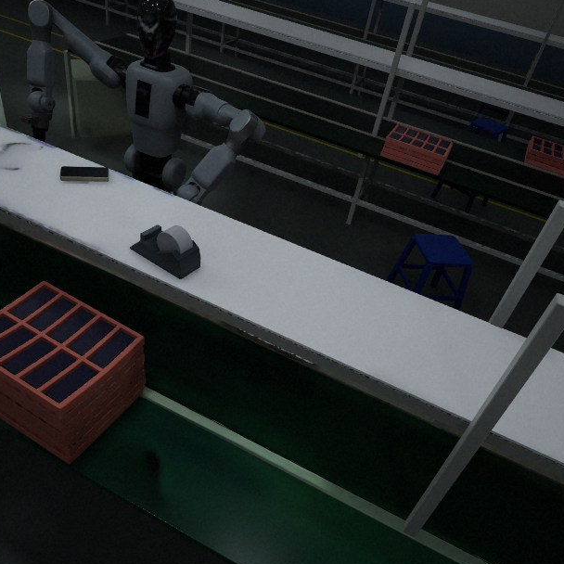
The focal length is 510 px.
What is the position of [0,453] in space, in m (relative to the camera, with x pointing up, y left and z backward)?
(-0.723, 1.189, -2.158)

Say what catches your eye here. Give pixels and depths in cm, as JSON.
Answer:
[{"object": "red tray", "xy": [65, 334], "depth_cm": 144.7}, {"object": "black tape dispenser", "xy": [162, 248], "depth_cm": 134.9}]

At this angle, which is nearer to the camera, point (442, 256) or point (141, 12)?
point (141, 12)

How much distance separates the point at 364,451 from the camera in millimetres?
1594

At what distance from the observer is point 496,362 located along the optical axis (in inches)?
51.19

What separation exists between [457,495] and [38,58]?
2296 mm

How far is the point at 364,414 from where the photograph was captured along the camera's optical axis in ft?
5.59

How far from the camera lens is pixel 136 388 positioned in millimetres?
1559

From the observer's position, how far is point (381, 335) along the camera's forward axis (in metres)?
1.31

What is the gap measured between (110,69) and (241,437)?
1.65 meters

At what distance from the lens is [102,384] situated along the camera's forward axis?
1.38 meters

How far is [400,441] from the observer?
164.5 centimetres

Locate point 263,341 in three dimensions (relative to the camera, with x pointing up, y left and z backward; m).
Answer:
(-0.220, 0.066, -1.872)

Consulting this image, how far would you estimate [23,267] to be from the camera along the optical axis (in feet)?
6.50

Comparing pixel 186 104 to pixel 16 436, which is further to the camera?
pixel 186 104

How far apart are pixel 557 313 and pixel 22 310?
54.31 inches

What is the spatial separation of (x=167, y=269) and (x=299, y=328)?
387 mm

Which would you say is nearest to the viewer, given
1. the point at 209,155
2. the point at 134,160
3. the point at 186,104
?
the point at 209,155
